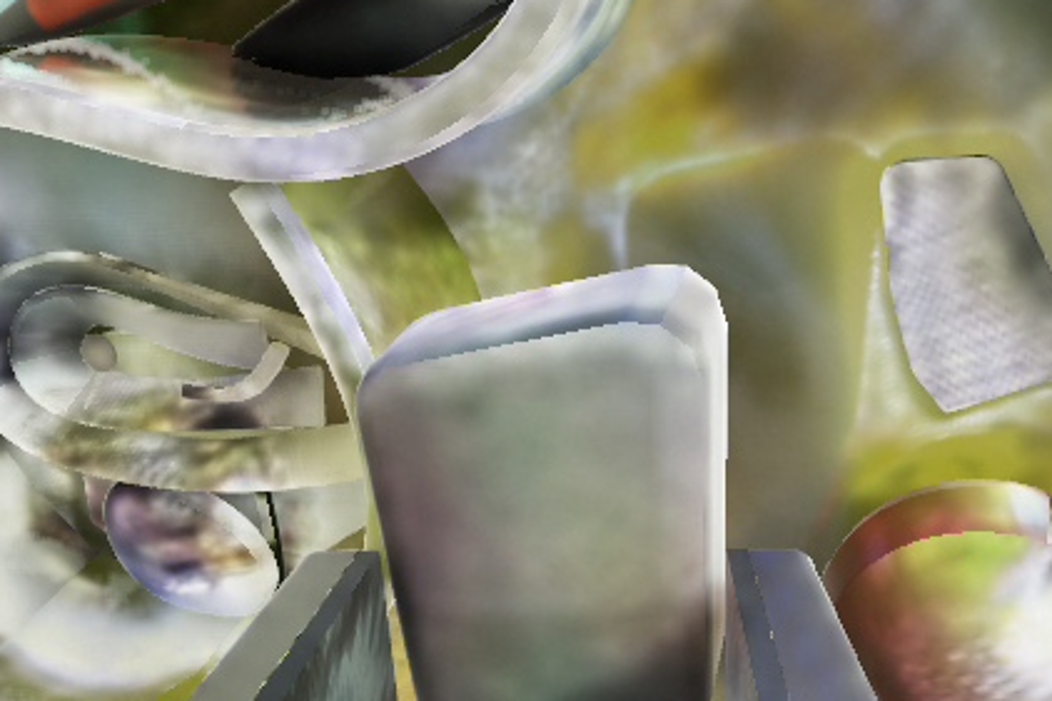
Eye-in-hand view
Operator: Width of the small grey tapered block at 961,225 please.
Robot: 20 mm.
